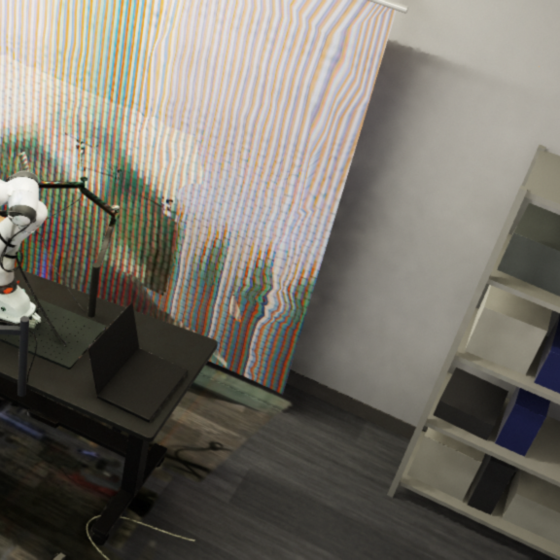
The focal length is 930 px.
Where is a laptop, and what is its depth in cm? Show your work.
Pixel: (112, 354)
Edges: (99, 335), (166, 399)
Size in pixels = sqrt((166 - 99)^2 + (399 - 335)^2) = 93 px
Actual size: about 38.0 cm
Distance = focal length * actual size / size in pixels = 930 * 38.0 / 93 = 380.0 cm
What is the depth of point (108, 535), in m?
4.054
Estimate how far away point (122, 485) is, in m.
4.172
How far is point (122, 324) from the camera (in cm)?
376.3
